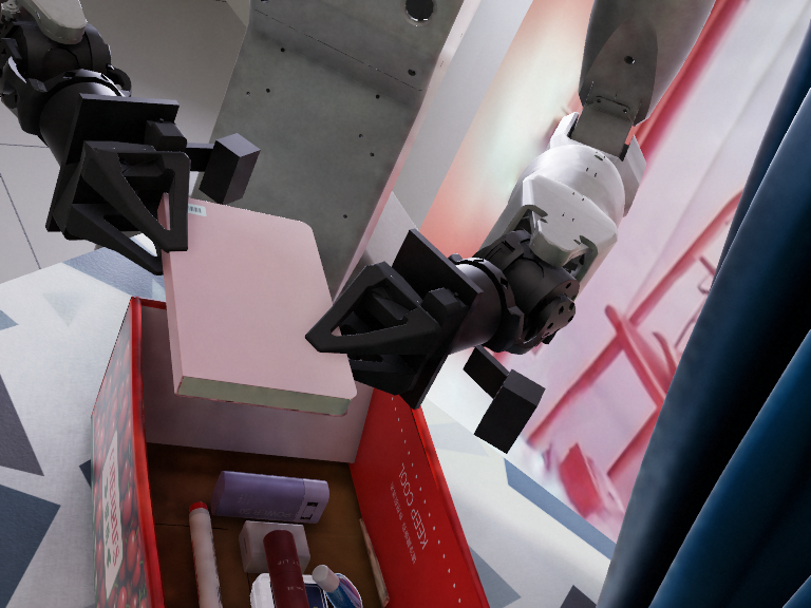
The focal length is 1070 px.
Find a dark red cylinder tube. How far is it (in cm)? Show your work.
Position in the image: (276, 549)
Endpoints: (269, 573), (300, 567)
Size in pixels = sqrt((300 - 269)**2 + (573 - 567)**2) = 32 px
True size ~ 2.2 cm
Distance from the camera = focal length * true size / size in pixels = 1070 * 2.2 / 32 = 73.6 cm
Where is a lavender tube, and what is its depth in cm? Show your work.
Position in the image: (228, 499)
Endpoints: (212, 492), (328, 501)
Size in pixels = sqrt((328 - 212)**2 + (501 - 492)**2) = 116 px
True size ~ 8.8 cm
Distance from the camera = focal length * true size / size in pixels = 1070 * 8.8 / 116 = 81.2 cm
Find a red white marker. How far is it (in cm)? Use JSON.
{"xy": [203, 525], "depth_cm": 77.1}
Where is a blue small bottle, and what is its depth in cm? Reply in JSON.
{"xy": [346, 591], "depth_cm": 75.7}
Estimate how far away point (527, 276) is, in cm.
75.8
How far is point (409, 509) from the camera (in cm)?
77.0
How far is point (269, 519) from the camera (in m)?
0.82
